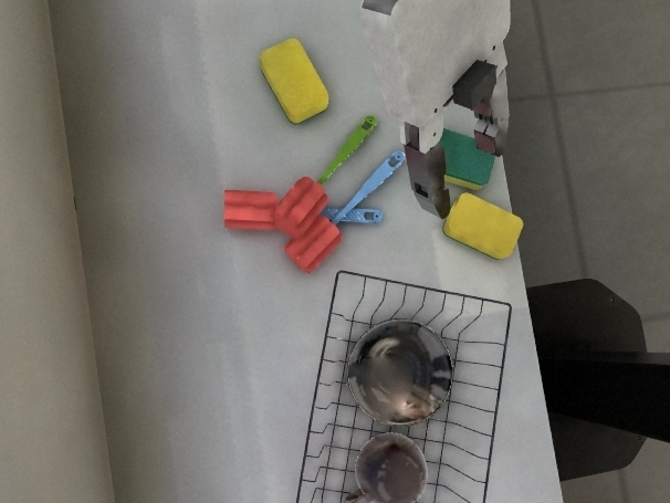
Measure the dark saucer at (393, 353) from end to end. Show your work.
Actual size ~ 15.7 cm
Opposite edges: (400, 318), (400, 426)
Apparent size = 426 - 318 = 108 px
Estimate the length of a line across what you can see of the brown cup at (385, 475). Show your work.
Actual size ~ 10.3 cm
Opposite edges: (355, 466), (424, 487)
Apparent size = sqrt((424 - 355)**2 + (487 - 466)**2) = 72 px
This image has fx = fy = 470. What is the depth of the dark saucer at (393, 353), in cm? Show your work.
Distance from the camera = focal length * actual size / apparent size = 470 * 15.7 / 108 = 68.3 cm
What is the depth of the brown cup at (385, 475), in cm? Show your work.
Distance from the camera = focal length * actual size / apparent size = 470 * 10.3 / 72 = 67.2 cm
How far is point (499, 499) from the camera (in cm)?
71.9
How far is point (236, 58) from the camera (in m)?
0.719
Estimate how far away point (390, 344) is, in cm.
70.0
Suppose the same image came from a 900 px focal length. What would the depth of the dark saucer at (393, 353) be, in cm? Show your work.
Distance from the camera = focal length * actual size / apparent size = 900 * 15.7 / 108 = 130.8 cm
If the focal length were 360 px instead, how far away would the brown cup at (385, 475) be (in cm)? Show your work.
Distance from the camera = focal length * actual size / apparent size = 360 * 10.3 / 72 = 51.5 cm
